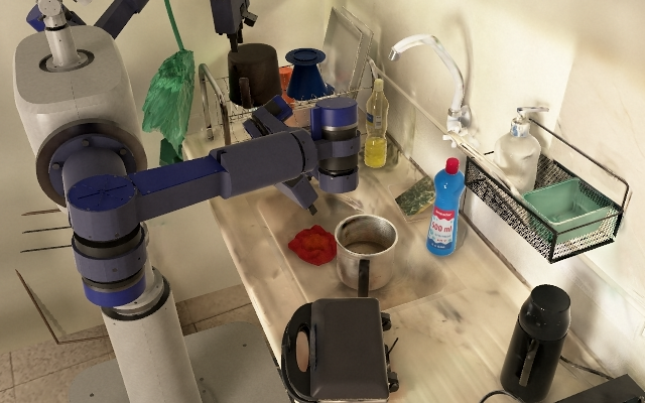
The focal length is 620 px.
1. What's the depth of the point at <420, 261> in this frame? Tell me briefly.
Estimated at 1.49 m.
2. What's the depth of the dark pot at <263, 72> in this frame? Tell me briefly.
Estimated at 1.60 m.
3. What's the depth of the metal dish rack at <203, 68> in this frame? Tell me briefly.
Estimated at 1.66 m.
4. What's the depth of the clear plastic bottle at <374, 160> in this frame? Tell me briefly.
Estimated at 1.72 m.
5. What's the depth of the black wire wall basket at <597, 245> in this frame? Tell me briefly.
Estimated at 1.05 m.
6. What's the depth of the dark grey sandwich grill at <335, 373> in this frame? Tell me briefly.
Estimated at 1.10 m.
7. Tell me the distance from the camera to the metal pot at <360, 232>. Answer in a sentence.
That's 1.57 m.
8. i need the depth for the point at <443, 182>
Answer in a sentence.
It's 1.34 m away.
